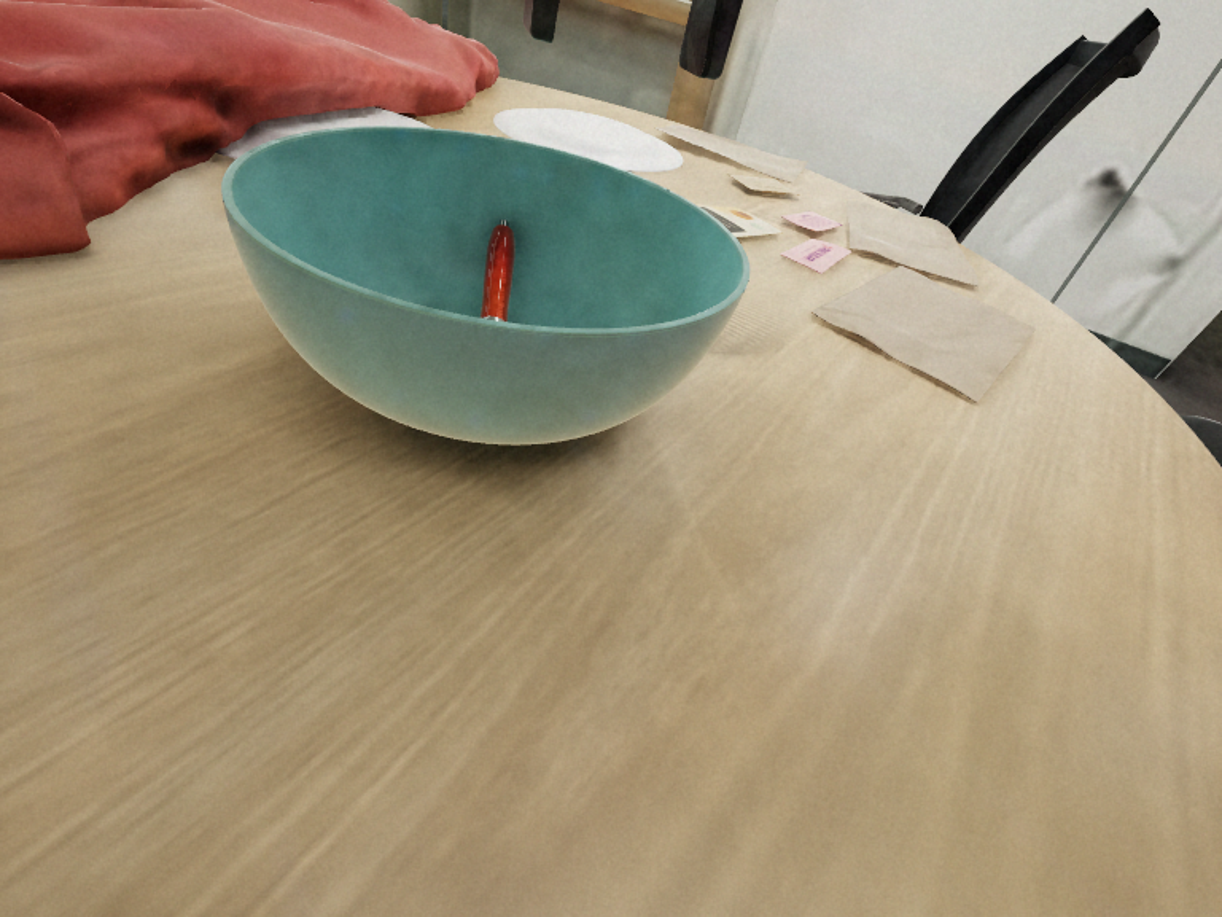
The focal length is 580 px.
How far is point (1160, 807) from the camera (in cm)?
15.6
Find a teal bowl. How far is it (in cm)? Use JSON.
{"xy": [406, 214], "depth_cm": 26.2}
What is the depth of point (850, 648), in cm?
17.5
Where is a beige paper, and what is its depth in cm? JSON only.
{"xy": [923, 327], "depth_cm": 37.6}
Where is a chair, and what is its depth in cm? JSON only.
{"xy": [1044, 91], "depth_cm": 91.4}
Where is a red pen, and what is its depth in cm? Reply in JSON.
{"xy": [500, 258], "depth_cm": 24.9}
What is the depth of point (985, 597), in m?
0.20
